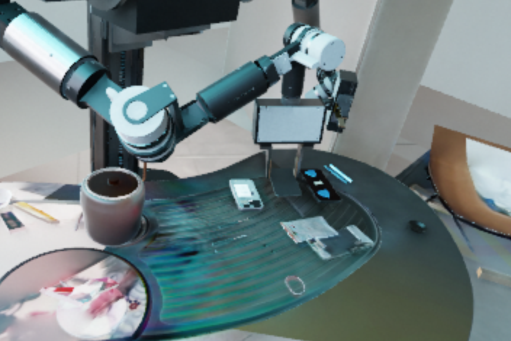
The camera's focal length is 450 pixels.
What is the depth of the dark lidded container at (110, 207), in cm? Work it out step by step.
True size: about 11.0 cm
Edges: (81, 207), (143, 207)
Apparent size = 143 - 81 = 62 px
Depth = focal length * true size / apparent size = 450 * 11.0 / 62 = 79.8 cm
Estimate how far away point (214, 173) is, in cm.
112.5
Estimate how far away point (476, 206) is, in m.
1.828
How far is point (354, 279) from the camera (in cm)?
88.3
